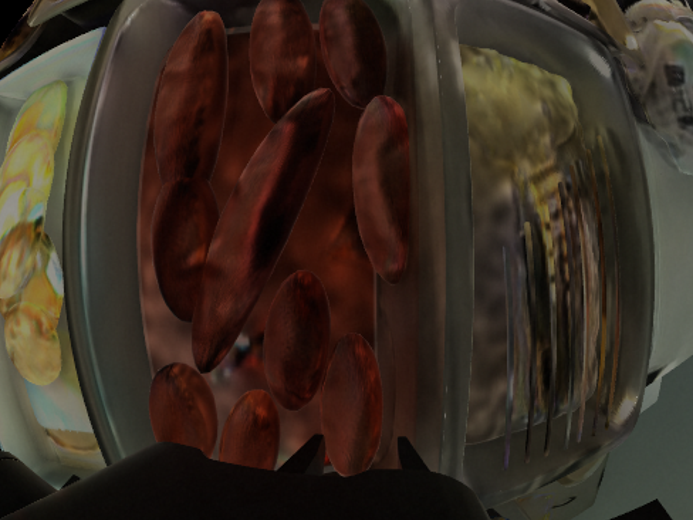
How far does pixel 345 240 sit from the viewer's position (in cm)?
15.8

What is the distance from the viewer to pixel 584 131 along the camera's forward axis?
0.617 ft

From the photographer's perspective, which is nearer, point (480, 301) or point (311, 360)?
point (311, 360)

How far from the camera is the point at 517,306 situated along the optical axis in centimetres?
15.9

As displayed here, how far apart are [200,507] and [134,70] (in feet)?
0.648

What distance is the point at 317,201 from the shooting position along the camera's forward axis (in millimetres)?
156

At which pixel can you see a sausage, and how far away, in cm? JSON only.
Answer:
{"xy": [344, 412], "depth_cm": 13.2}

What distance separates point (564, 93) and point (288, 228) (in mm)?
235

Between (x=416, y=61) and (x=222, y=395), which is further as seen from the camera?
(x=222, y=395)

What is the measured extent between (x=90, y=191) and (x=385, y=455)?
0.201 meters

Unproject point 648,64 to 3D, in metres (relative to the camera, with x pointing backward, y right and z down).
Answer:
(-0.171, 0.298, -0.220)

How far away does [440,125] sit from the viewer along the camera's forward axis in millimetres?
128

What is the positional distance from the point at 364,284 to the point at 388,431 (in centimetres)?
8.0

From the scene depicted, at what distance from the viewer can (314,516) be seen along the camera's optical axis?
1.9 cm

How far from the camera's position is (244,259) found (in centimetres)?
12.5

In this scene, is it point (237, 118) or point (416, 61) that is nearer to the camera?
point (416, 61)

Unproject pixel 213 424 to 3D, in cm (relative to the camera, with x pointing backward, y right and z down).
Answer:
(-12.6, -6.6, 7.5)

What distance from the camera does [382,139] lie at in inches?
5.10
